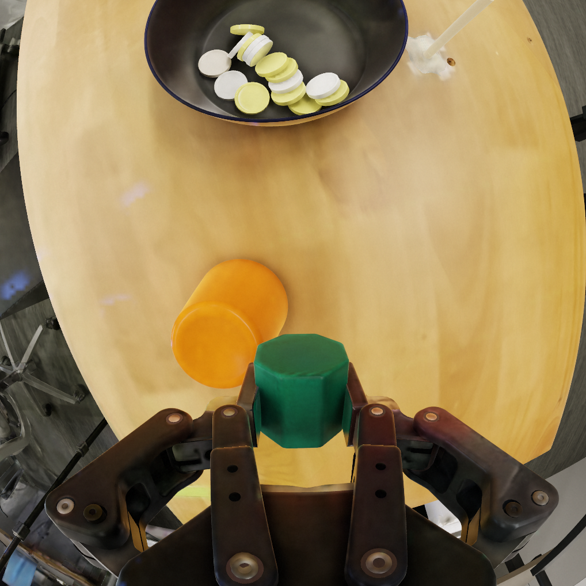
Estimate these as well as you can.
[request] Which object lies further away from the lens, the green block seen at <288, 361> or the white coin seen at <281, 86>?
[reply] The white coin
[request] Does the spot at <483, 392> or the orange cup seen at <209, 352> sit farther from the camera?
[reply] The spot at <483, 392>
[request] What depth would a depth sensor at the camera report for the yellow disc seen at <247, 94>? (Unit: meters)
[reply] 0.186 metres
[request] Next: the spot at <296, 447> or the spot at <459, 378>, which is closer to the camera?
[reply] The spot at <296, 447>
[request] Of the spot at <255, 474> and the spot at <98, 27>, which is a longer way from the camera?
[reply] The spot at <98, 27>
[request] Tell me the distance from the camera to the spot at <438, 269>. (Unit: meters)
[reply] 0.230 metres
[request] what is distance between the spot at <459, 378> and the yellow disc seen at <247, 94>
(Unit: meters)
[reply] 0.318 metres
